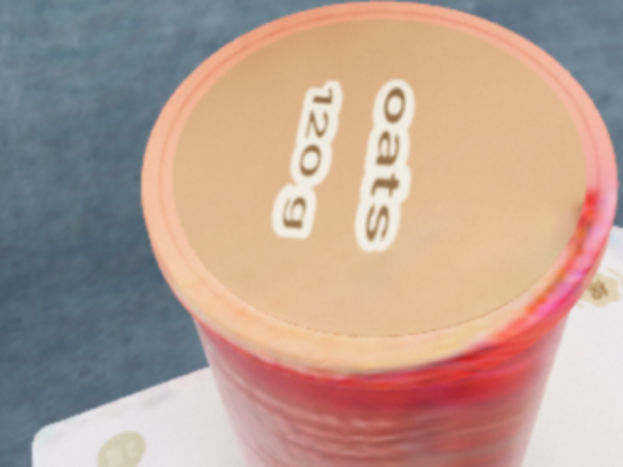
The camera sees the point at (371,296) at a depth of 0.250 m.
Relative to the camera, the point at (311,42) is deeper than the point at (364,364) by 0.055 m.
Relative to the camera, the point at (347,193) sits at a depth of 0.267 m.
